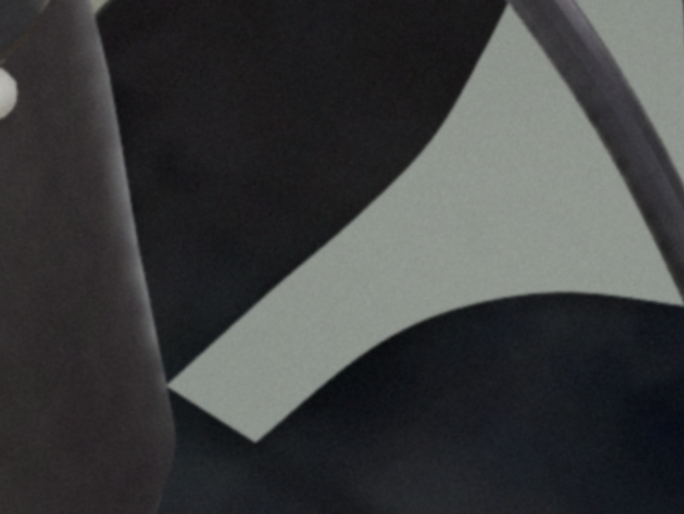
(1) How far away from the viewer does point x=512, y=4 sit (millimetres)?
Solution: 464
(2) Tell me how far into the scene point x=70, y=204 sits, measured from the camera. [millimetres]
Solution: 470
(3) Estimate the distance from the camera to point x=17, y=219. [millimetres]
Solution: 465
(4) Would you say point x=57, y=364 lies more than 300 millimeters from where the camera is? Yes or no?
Solution: yes
